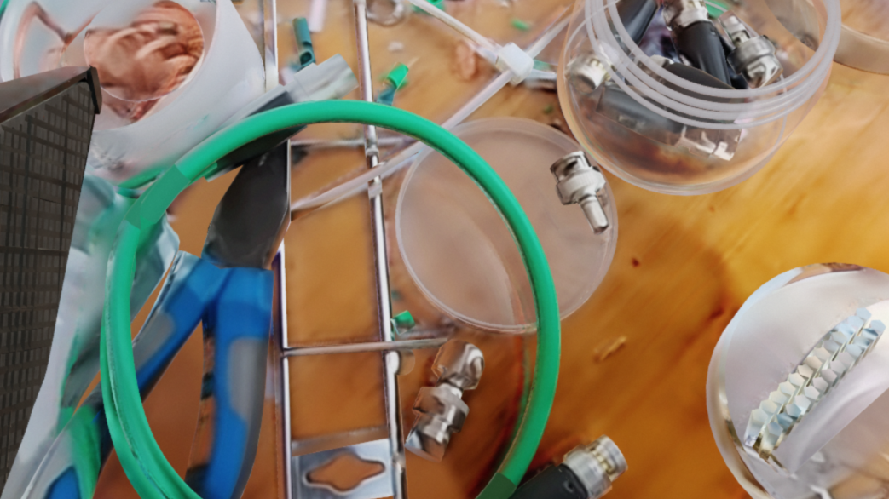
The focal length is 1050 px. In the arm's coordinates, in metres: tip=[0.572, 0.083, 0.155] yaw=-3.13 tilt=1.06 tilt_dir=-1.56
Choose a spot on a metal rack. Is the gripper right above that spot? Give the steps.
Metal rack: pixel (348, 472)
Spot straight below the gripper: (442, 396)
Gap right in the image ~ -0.024 m
Gap up in the image ~ -0.018 m
Image right, in the arm's axes = (cos(yaw), sin(yaw)) = (cos(-3.13), sin(-3.13)) = (-1.000, -0.012)
Image up, in the arm's axes = (-sin(yaw), cos(yaw)) = (0.012, -1.000)
Move = gap right * image right + gap up * image up = -0.024 * (-1.000, -0.012) + (-0.018) * (0.012, -1.000) = (0.024, 0.018) m
Goal = tip + move = (0.572, 0.083) + (0.024, 0.018) = (0.596, 0.101) m
Length of the move = sqrt(0.024**2 + 0.018**2) = 0.030 m
Lined up (within 0.02 m)? 0.030 >= 0.02, so no
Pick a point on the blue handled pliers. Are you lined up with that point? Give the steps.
Blue handled pliers: pixel (222, 287)
Spot straight below the gripper: (442, 396)
Gap right in the image ~ -0.059 m
Gap up in the image ~ 0.026 m
Image right, in the arm's axes = (cos(yaw), sin(yaw)) = (cos(-3.13), sin(-3.13)) = (-1.000, -0.012)
Image up, in the arm's axes = (-sin(yaw), cos(yaw)) = (0.012, -1.000)
Move = gap right * image right + gap up * image up = -0.059 * (-1.000, -0.012) + 0.026 * (0.012, -1.000) = (0.059, -0.025) m
Goal = tip + move = (0.572, 0.083) + (0.059, -0.025) = (0.631, 0.058) m
Length of the move = sqrt(0.059**2 + (-0.025)**2) = 0.064 m
Lined up (within 0.02 m)? 0.064 >= 0.02, so no
